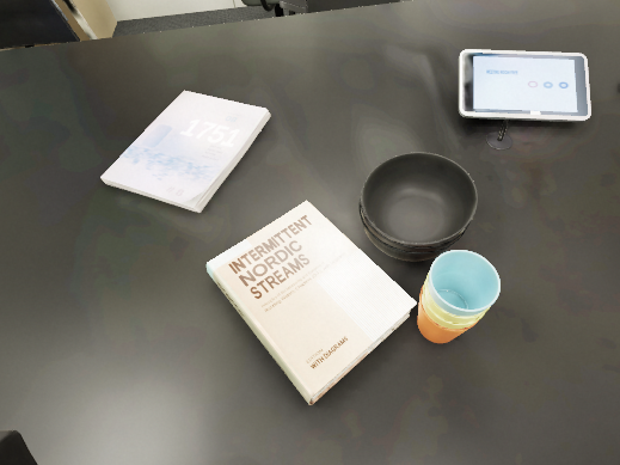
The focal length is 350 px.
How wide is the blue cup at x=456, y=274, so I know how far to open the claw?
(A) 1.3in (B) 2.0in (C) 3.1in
(C)
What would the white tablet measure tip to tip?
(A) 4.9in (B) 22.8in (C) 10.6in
(C)
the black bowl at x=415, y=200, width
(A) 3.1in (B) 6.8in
(B)
